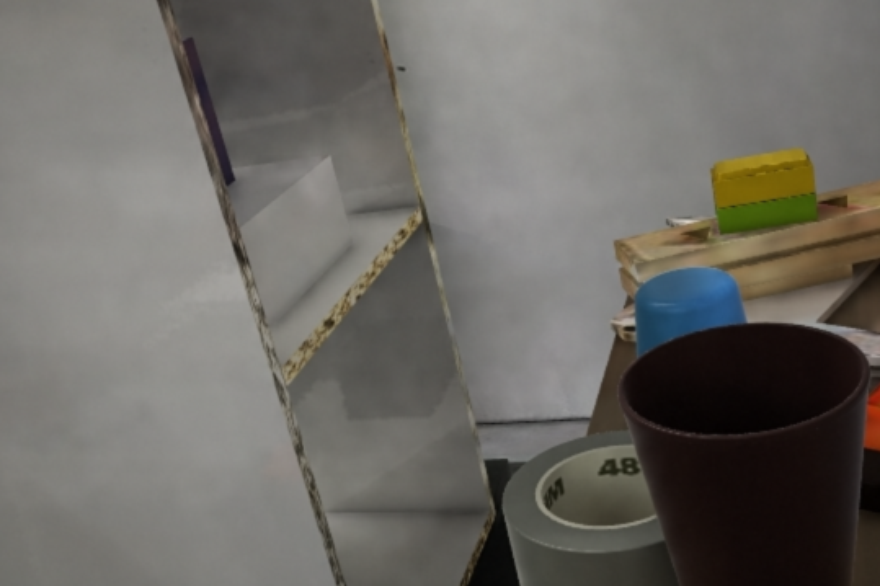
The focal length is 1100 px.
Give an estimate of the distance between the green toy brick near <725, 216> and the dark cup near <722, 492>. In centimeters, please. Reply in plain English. 40.6 cm
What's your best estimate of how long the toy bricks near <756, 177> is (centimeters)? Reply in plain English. 6.5 cm, roughly.
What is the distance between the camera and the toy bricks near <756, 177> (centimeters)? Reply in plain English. That's 73.7 cm.
